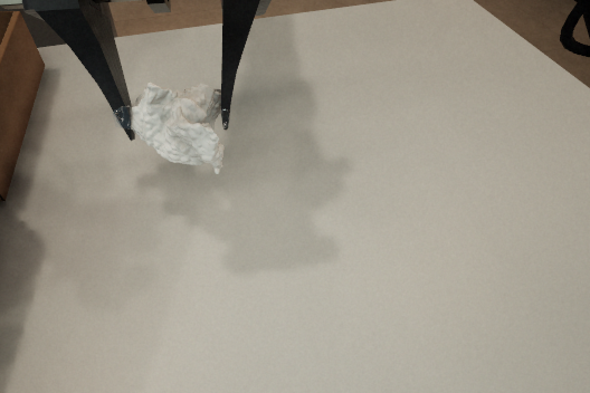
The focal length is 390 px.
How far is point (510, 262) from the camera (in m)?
0.315
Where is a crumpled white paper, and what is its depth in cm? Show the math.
Pixel: (174, 137)
Endpoints: (176, 163), (178, 90)
Apparent span = √((178 - 176)² + (163 - 90)²) = 73 px
Actual span ≈ 4.5 cm
Distance from the camera = focal length · actual span / apparent span = 390 · 4.5 / 73 = 24.0 cm
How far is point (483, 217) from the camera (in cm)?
34.2
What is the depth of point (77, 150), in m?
0.357
